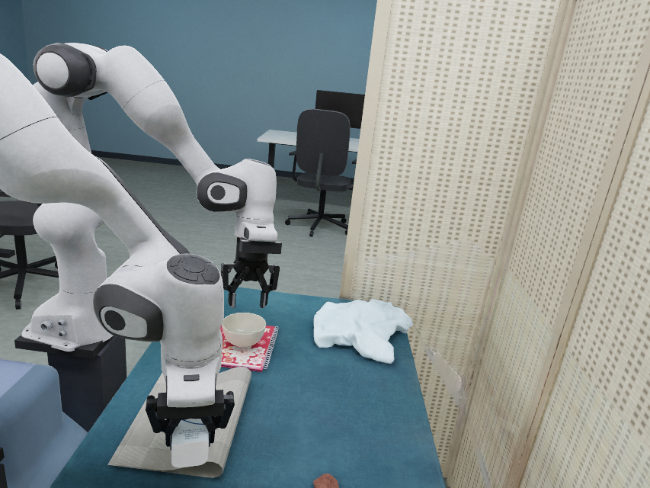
[request] Compute the norm of the vector from pixel 531,313 to the cream bowl @ 240,330. Round it. Tell me briefly.
[reply] About 0.8 meters, straight-line.
[request] Need to know the nearer one: the cream bowl @ 240,330 or pixel 589,256. Tell me briefly.
[reply] I'd say pixel 589,256.
[request] Can you tell how far pixel 332,364 is from the camera? Round it. Tell me briefly.
[reply] The camera is 1.3 meters from pixel 332,364.
[request] distance from camera to the white cloth @ 350,328? Round it. Tell me briefly.
[reply] I'd say 1.4 meters.
